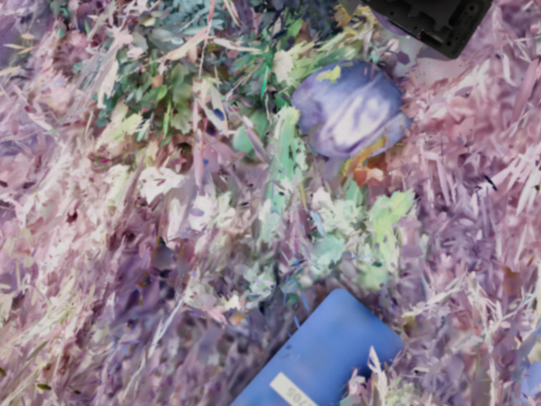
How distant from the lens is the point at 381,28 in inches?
28.03

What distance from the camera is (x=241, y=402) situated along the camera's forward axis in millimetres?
670

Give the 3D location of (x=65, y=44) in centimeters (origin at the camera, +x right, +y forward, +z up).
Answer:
(-18.4, 74.2, 14.2)

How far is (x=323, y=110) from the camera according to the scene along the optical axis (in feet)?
2.300

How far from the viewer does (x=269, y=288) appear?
0.692 meters

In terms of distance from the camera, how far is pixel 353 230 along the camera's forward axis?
697 millimetres

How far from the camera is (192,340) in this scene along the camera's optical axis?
70.4 cm

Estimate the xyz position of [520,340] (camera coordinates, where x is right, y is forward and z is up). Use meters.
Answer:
(0.204, 0.680, -0.112)

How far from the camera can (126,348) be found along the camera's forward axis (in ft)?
2.245

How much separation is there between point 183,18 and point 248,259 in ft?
0.693

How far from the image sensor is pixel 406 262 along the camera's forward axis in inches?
27.60

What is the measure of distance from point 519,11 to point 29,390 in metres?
0.530

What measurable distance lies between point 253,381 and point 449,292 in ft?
0.568

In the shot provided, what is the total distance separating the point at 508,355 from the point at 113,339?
324mm

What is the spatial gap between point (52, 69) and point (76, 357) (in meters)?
0.248

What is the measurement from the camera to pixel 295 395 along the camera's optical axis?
67.0 cm

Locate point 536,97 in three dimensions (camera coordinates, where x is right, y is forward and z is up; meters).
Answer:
(0.228, 0.719, 0.091)

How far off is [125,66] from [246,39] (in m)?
0.123
